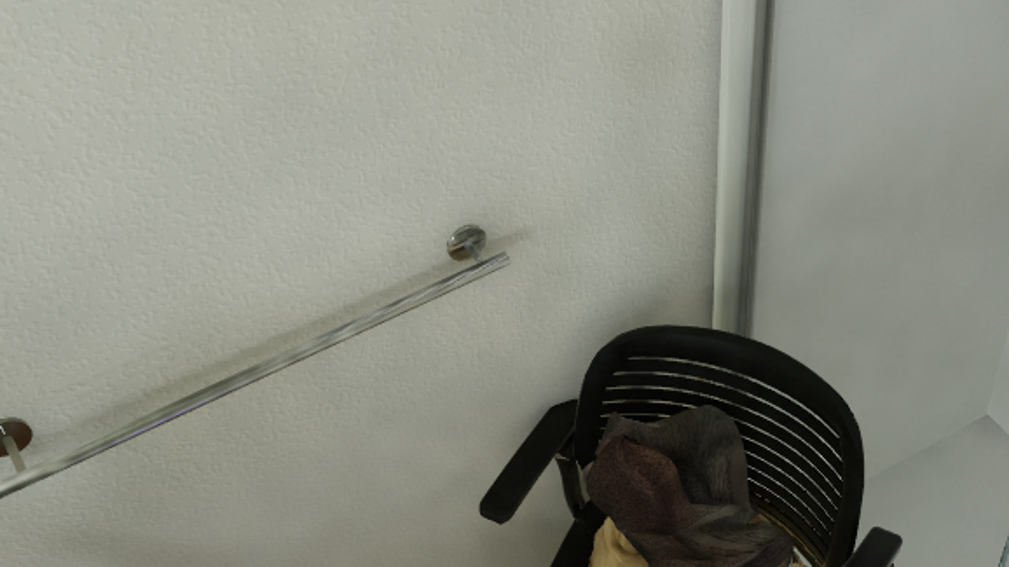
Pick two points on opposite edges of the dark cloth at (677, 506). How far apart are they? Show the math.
True span: about 20.6 cm
Edge pixels: (623, 533), (747, 473)
Span in pixels = sqrt((747 - 623)^2 + (533 - 473)^2) = 138 px
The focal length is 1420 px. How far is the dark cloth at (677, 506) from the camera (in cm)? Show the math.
Distance from the camera = focal length * true span / span in pixels = 1420 * 20.6 / 138 = 212.0 cm
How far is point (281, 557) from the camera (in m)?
2.09
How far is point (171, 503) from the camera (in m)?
1.89
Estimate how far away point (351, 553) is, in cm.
218.1
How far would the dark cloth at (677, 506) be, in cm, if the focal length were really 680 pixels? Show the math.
Distance from the camera = focal length * true span / span in pixels = 680 * 20.6 / 138 = 101.5 cm
